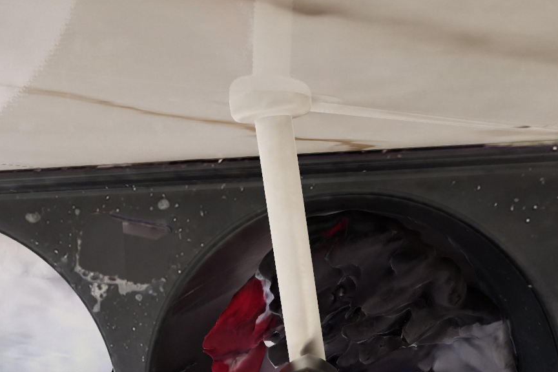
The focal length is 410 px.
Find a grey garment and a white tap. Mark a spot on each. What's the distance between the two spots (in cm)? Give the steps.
Grey garment: pixel (480, 363), depth: about 50.0 cm
White tap: pixel (270, 106), depth: about 16.4 cm
Difference in the image plane: about 31.2 cm
Depth difference = 50.0 - 16.4 = 33.6 cm
Distance = sqrt(difference in the image plane^2 + depth difference^2) = sqrt(31.2^2 + 33.6^2) = 45.9 cm
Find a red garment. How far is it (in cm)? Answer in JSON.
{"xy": [240, 366], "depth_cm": 52.1}
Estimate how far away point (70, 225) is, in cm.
45.5
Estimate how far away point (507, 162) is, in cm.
42.3
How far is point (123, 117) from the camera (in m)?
0.198
